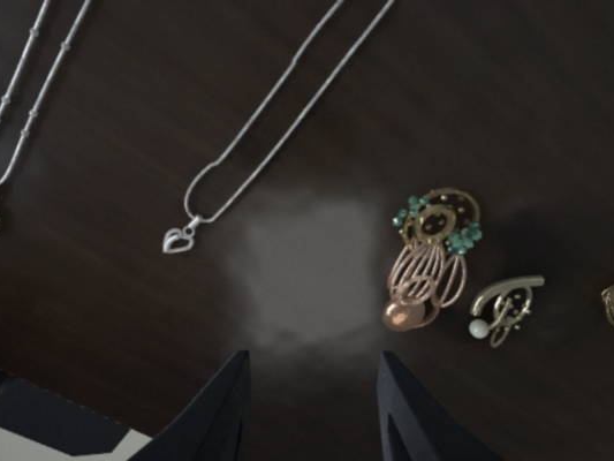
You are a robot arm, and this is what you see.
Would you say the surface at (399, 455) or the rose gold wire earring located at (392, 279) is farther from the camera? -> rose gold wire earring located at (392, 279)
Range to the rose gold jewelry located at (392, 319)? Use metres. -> 0.156
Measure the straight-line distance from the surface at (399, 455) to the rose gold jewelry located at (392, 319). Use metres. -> 0.068
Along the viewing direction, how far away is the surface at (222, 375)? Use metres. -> 0.090
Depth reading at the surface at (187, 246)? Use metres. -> 0.153
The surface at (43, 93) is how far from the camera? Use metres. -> 0.130
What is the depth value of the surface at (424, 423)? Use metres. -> 0.071
